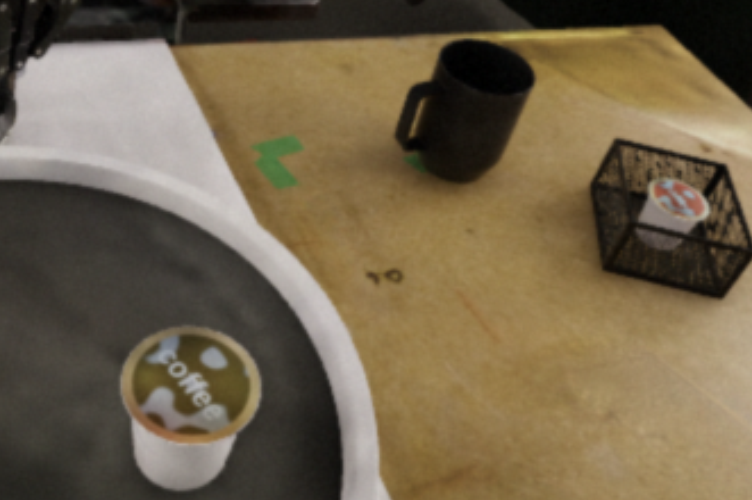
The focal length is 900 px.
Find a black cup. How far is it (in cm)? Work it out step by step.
Pixel: (455, 114)
Edges: (431, 172), (495, 43)
Size in pixels = √((495 − 431)² + (172 − 43)²) = 144 px
Physical size ≈ 12.4 cm
Distance from the camera = focal length × physical size ÷ size in pixels = 900 × 12.4 ÷ 144 = 77.5 cm
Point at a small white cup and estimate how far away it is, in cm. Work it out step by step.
Pixel: (203, 387)
Edges: (141, 470), (221, 334)
Size in pixels = √((221 − 141)² + (470 − 334)²) = 158 px
Physical size ≈ 5.9 cm
Distance from the camera = focal length × physical size ÷ size in pixels = 900 × 5.9 ÷ 158 = 33.6 cm
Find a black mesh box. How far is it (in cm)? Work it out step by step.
Pixel: (610, 257)
Edges: (590, 199), (751, 239)
Size in pixels = √((751 − 590)² + (239 − 199)²) = 166 px
Physical size ≈ 13.1 cm
Distance from the camera = focal length × physical size ÷ size in pixels = 900 × 13.1 ÷ 166 = 71.0 cm
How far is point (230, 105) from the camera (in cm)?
81.8
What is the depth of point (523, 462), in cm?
58.3
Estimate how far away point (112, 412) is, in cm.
36.1
